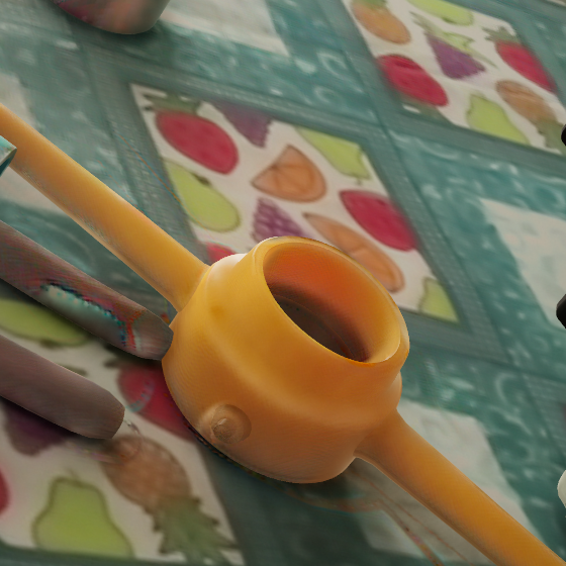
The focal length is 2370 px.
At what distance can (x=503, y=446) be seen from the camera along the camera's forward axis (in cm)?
65.5

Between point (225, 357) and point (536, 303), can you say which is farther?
point (536, 303)

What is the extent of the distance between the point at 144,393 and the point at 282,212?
0.373 ft

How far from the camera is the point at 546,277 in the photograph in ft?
2.42

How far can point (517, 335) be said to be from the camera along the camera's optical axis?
27.69 inches

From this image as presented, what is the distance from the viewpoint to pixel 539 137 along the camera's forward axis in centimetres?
80.8

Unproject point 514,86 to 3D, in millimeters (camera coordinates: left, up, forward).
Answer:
(-81, 69, 827)

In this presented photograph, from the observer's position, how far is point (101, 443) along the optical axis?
1.840 ft

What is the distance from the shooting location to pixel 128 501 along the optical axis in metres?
0.55

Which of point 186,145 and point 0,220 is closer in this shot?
point 0,220

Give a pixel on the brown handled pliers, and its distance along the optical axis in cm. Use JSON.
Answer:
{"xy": [42, 270], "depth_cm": 58.2}

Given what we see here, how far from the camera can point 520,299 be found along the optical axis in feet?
2.36

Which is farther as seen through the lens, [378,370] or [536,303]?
[536,303]

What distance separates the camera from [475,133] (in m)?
0.78

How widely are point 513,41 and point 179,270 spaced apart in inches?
11.51

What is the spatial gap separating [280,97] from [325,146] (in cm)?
2.2

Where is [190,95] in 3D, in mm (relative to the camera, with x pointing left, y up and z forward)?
(27, 56, 701)

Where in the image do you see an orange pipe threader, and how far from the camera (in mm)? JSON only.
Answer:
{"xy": [280, 328], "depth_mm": 571}

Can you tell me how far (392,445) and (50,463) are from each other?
0.305 feet
